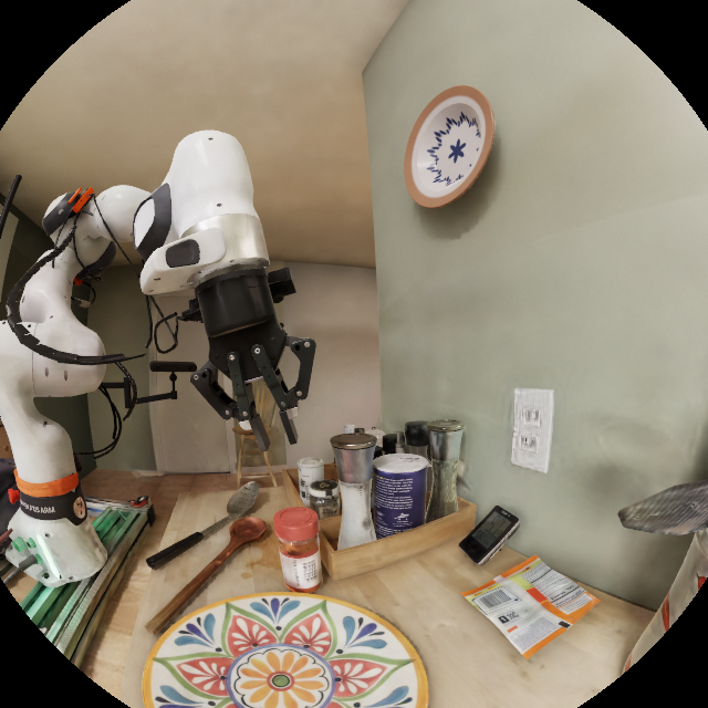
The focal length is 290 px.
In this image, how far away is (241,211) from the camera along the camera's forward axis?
0.762ft

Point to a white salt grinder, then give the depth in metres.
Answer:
(356,522), 0.361 metres

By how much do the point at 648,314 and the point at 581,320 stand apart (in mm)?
91

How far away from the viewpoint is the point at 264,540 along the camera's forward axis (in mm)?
407

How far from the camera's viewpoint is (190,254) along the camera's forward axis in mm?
203

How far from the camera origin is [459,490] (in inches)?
18.46

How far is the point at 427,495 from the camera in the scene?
0.489 meters

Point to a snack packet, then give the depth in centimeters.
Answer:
(544, 608), 17.1 centimeters

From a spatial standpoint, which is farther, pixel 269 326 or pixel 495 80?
pixel 495 80

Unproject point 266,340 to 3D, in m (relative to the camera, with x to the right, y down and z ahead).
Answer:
(-0.083, -0.013, 0.264)

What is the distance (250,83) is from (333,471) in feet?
5.068

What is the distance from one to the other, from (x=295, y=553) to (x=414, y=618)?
0.164m

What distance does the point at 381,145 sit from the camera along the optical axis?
71.5cm

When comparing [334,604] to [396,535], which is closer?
[334,604]

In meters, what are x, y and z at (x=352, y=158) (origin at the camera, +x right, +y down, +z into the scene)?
(-0.010, -1.179, 1.467)

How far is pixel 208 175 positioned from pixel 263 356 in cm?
18.5

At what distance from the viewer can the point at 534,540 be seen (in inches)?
11.83

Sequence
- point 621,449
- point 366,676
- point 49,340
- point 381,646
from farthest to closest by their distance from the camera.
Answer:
1. point 49,340
2. point 621,449
3. point 381,646
4. point 366,676

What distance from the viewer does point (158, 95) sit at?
711mm
